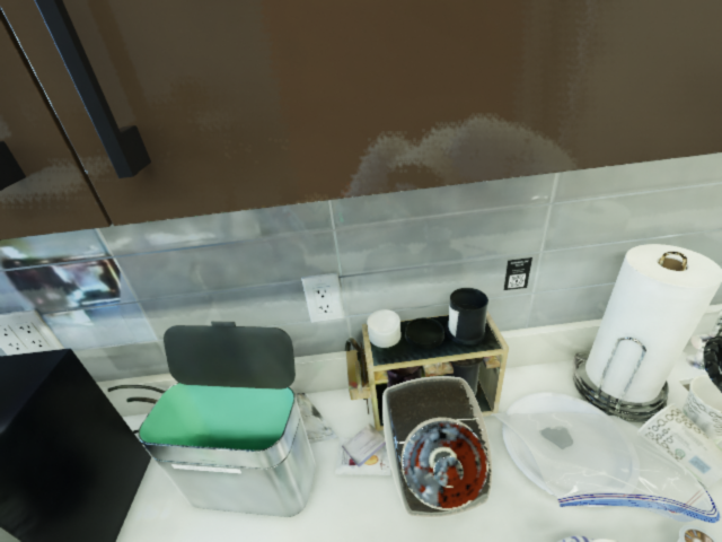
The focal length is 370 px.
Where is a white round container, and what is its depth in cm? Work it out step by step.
Position in the image: (388, 329)
Endpoints: (384, 309), (384, 347)
Span in pixels = 347 - 309 = 38 px
Actual span: about 7.5 cm
Distance = focal length * actual span / span in pixels = 370 * 7.5 / 38 = 73.0 cm
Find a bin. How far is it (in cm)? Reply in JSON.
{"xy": [252, 461], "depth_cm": 55.9}
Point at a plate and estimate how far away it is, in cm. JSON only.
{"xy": [553, 404], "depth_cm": 78.7}
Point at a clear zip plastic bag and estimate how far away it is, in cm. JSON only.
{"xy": [591, 470], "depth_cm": 60.4}
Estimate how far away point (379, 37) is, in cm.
23.5
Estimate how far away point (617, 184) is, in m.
0.668
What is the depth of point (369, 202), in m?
0.651
